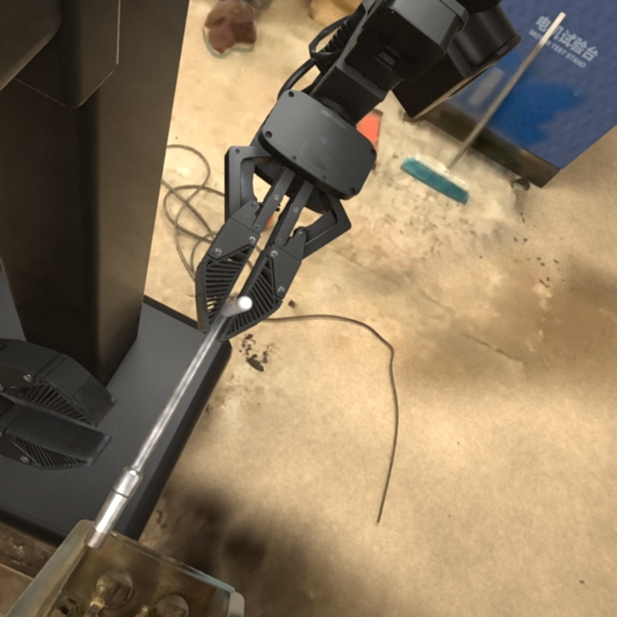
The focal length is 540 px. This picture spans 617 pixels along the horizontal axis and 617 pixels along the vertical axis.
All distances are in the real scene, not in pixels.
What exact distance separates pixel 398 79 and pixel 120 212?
40.2 centimetres

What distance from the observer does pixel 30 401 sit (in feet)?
1.117

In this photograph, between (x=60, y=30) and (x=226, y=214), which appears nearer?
(x=60, y=30)

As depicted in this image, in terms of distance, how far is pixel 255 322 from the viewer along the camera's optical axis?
35.6cm

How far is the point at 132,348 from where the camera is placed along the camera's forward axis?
1.230m

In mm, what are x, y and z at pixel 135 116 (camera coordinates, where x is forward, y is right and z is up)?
(522, -168, 187)

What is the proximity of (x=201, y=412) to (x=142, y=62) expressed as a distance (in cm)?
90.1

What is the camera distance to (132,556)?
1.359ft

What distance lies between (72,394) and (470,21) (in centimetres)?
40.5

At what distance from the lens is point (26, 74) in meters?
0.343

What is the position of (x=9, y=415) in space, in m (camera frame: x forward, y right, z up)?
(0.368, -0.204, -0.073)

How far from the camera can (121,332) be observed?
40.17 inches

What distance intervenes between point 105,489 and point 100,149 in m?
0.827

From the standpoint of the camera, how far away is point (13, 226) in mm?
632

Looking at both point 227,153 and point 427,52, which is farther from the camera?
point 227,153

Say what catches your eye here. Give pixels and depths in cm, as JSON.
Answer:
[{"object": "brown rag", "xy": [222, 26], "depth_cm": 198.8}]

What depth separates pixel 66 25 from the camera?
30.2cm

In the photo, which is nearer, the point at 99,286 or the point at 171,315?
the point at 99,286
